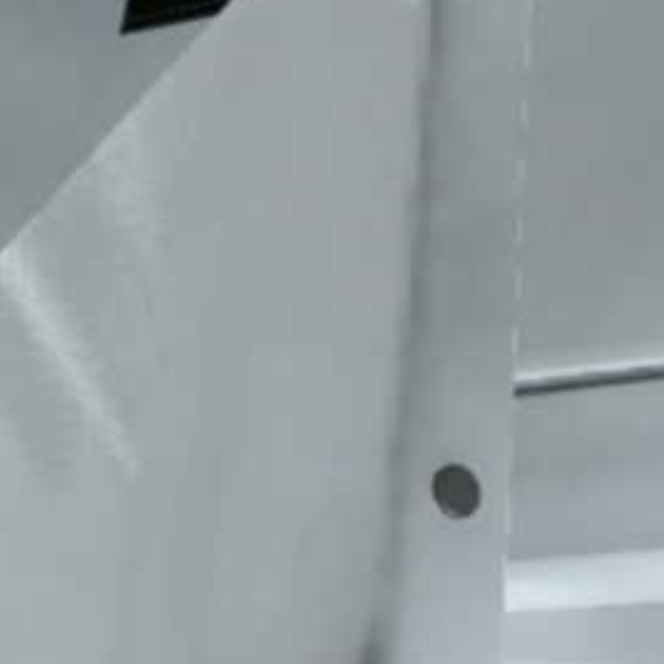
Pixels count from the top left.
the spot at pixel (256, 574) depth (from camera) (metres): 0.182
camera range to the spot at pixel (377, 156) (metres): 0.187
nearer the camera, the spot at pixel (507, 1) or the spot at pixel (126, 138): spot at pixel (507, 1)
